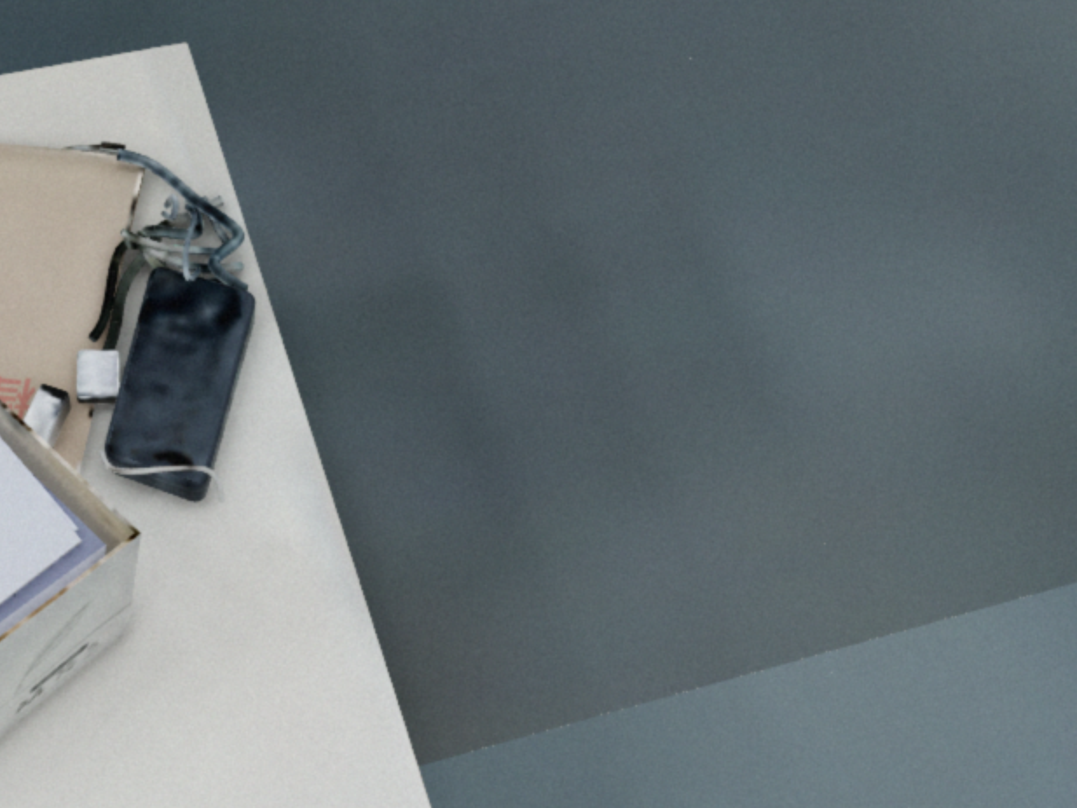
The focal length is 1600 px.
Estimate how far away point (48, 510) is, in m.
1.236
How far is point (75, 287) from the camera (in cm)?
153.9
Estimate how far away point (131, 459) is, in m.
1.449
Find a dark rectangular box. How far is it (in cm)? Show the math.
Pixel: (203, 370)
Endpoints: (125, 363), (235, 392)
Size in the image = sqrt((235 - 125)^2 + (392 - 363)^2) = 114 px
Actual size ≈ 10.5 cm
Distance from the camera = focal length * actual size / size in the image = 1600 * 10.5 / 114 = 147.4 cm
